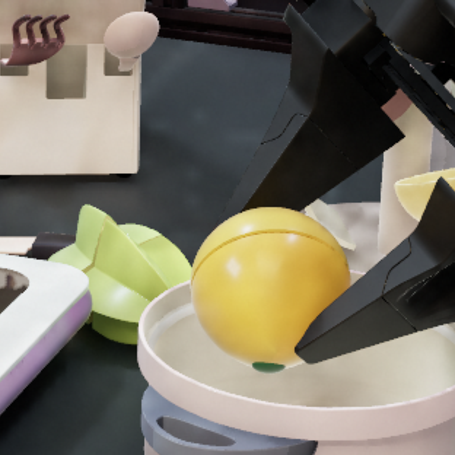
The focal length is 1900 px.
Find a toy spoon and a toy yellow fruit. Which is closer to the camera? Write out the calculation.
Toy spoon: pixel (131, 41), depth ≈ 85.0 cm
Toy yellow fruit: pixel (276, 253), depth ≈ 58.6 cm
Comparison: 58.6 < 85.0
Closer to the camera: toy yellow fruit
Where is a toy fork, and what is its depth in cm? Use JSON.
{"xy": [24, 54], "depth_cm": 84.9}
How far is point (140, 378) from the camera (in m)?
0.72
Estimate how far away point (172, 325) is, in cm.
64.8
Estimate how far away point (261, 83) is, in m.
1.07
